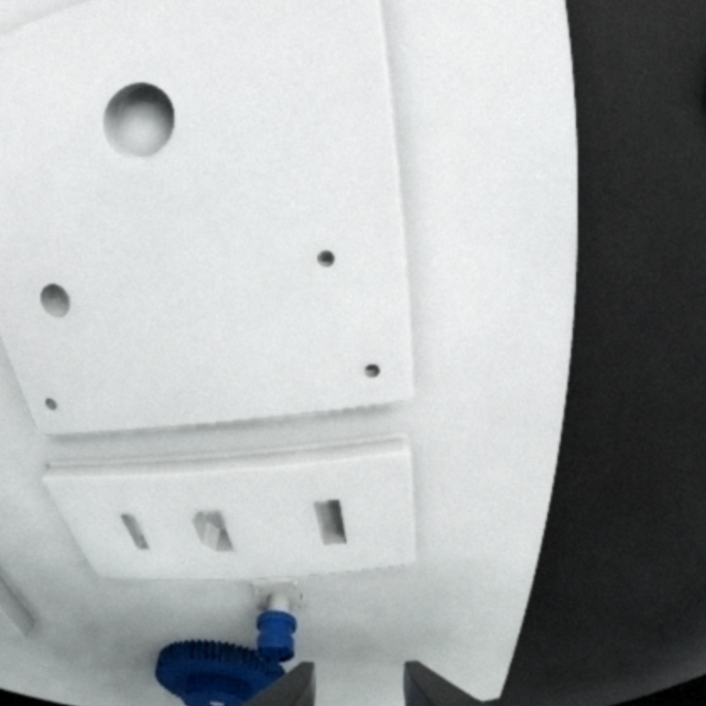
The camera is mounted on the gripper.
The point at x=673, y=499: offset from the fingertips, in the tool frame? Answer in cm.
13.8 to the right, 2.7 up, 5.1 forward
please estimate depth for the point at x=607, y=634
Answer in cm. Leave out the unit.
21.3
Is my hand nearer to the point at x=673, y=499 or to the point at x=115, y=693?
point at x=673, y=499
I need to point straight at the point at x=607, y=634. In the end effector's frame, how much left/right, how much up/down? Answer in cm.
14.4 to the right, 7.3 down
